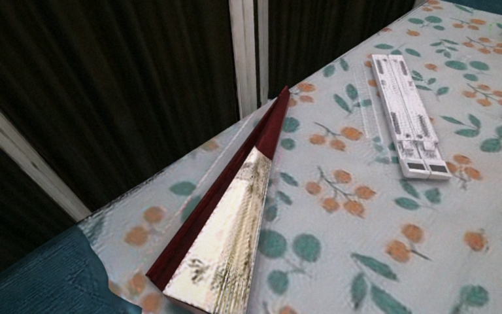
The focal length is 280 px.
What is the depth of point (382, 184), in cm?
34.3
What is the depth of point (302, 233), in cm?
30.7
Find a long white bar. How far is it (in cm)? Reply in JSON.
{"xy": [413, 114], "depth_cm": 40.2}
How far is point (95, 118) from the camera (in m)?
0.613
